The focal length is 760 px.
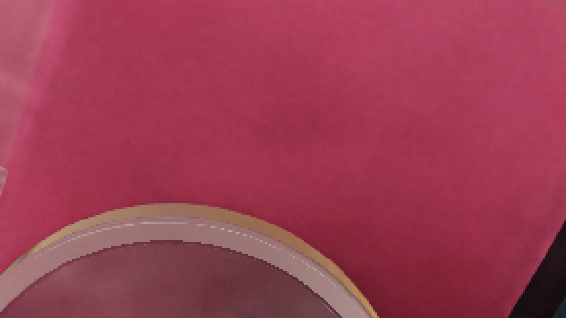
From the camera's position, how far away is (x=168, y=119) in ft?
0.501

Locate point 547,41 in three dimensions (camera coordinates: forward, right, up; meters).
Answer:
(0.152, 0.052, 0.023)

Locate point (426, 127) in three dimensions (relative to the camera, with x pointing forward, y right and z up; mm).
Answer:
(155, 29, 6)

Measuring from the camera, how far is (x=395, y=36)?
15.0 centimetres

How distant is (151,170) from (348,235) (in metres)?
0.043

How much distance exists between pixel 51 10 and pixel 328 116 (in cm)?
5.8

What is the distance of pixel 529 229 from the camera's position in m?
0.161

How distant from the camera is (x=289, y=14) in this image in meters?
0.149

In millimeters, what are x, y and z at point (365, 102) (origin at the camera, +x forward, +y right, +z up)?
(153, 17, 11)

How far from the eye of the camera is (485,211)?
159 millimetres

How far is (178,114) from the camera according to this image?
152 millimetres

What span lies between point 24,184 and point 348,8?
75mm

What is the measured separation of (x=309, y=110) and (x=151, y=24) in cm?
3.6

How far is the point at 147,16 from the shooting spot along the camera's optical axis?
14.8 cm

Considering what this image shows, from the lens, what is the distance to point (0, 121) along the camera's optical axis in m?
0.151

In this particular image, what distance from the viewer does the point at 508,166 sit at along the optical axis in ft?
0.516
